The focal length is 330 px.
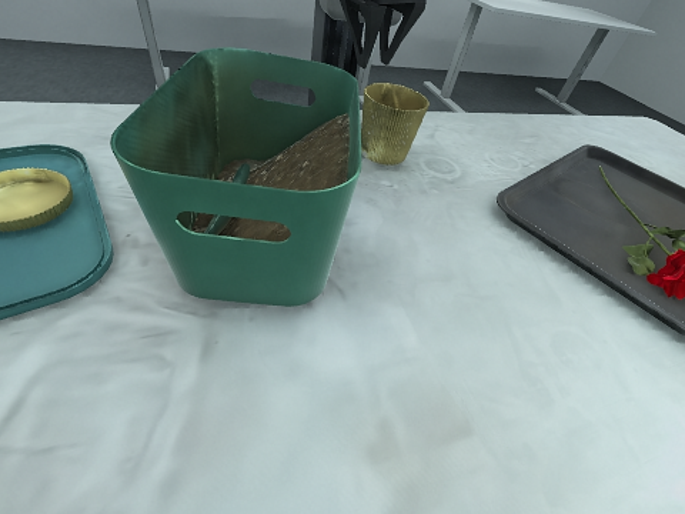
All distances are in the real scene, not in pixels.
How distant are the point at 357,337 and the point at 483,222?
271 millimetres

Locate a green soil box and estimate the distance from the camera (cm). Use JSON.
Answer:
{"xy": [210, 129], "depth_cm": 38.9}

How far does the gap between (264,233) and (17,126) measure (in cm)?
41.6

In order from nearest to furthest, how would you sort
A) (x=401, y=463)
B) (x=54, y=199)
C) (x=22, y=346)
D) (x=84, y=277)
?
1. (x=401, y=463)
2. (x=22, y=346)
3. (x=84, y=277)
4. (x=54, y=199)

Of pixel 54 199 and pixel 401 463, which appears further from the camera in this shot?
pixel 54 199

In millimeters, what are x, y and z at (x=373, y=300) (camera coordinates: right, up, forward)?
(33, -45, 342)

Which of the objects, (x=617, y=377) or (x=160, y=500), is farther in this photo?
(x=617, y=377)

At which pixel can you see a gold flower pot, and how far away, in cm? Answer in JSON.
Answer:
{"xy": [387, 120], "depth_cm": 46.9}

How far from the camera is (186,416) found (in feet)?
0.81

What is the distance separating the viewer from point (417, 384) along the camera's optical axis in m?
0.29

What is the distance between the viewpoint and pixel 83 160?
42.0 cm

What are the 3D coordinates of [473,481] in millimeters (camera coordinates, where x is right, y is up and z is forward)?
(96, -165, 241)

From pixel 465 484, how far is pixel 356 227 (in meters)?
0.28

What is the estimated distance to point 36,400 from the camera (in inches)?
9.45

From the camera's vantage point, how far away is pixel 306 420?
10.03 inches

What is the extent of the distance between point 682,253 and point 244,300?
514mm

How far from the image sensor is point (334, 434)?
0.25 m

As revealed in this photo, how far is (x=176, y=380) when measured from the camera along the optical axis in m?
0.26

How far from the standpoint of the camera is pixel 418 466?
0.799 feet
